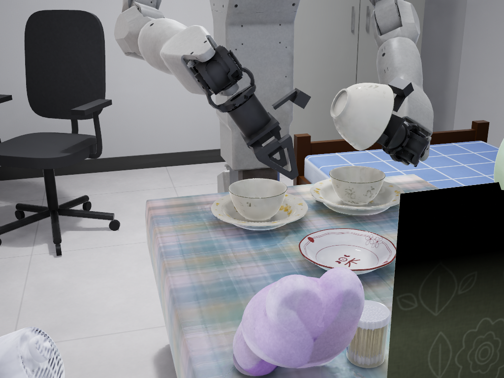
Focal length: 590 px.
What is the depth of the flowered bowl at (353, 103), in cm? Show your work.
Actual span ≈ 12.1 cm
Edge pixels: (341, 135), (385, 84)
Span in the image = √((385 − 341)² + (135 − 84)²) = 67 px
Depth = focal length × actual span / span in the image = 590 × 12.1 / 67 = 106.6 cm
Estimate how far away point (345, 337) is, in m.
0.704
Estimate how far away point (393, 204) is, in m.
1.316
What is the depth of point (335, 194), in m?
1.458
